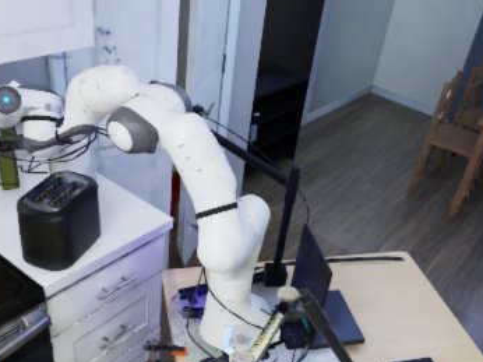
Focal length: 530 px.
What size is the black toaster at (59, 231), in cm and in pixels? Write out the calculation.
Actual size ≈ 28.4 cm
Opposite edges: (54, 172), (63, 269)
Size in pixels = √((63 - 54)² + (269 - 172)²) = 97 px
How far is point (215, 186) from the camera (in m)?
1.162
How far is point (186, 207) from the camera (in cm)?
264.5
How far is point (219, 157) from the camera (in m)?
1.166
